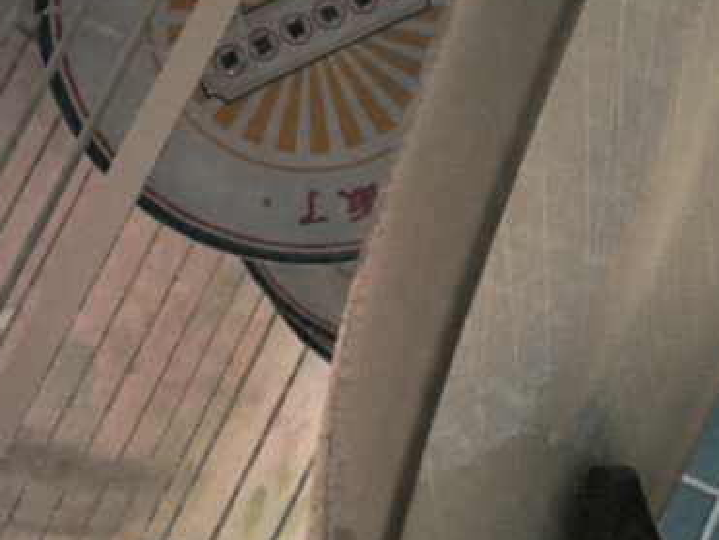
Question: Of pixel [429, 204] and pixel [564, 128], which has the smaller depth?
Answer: I'd say pixel [429, 204].

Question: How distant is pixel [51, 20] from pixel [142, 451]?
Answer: About 28.0 centimetres apart.

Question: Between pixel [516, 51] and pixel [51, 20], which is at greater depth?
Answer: Probably pixel [51, 20].

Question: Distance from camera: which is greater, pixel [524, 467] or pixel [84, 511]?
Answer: Pixel [84, 511] is deeper.

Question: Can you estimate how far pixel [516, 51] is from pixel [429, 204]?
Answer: About 1.2 centimetres, straight-line.

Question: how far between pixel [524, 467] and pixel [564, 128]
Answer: Just about 7.5 centimetres.

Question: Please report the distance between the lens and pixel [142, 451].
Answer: 54.3 centimetres, roughly.

